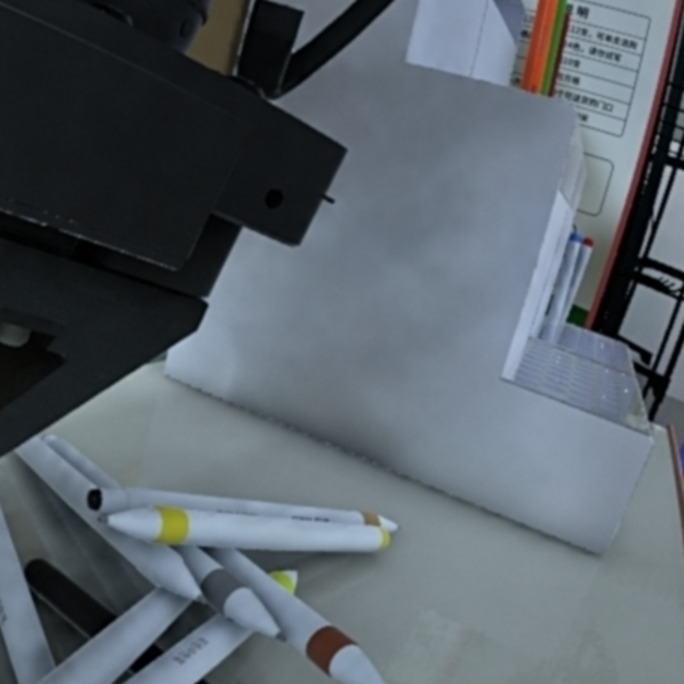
Looking at the surface at (450, 419) and the white angular panel @ (501, 45), what sits nearer the lens is the surface at (450, 419).
Looking at the surface at (378, 119) and the surface at (126, 491), what sits nearer the lens is the surface at (126, 491).
Looking at the surface at (36, 173) and the surface at (515, 168), what sits nearer the lens is the surface at (36, 173).
